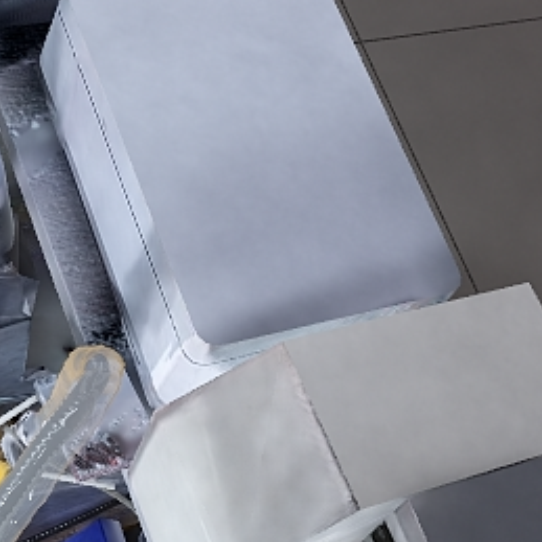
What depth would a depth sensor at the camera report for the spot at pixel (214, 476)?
Approximately 67.8 cm
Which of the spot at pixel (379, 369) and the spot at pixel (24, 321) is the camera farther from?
The spot at pixel (24, 321)
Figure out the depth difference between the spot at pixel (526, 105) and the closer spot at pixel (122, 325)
Approximately 167.9 cm
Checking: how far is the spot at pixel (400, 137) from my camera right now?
Approximately 237.8 cm
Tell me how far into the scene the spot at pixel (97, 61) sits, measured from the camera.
Approximately 79.6 cm
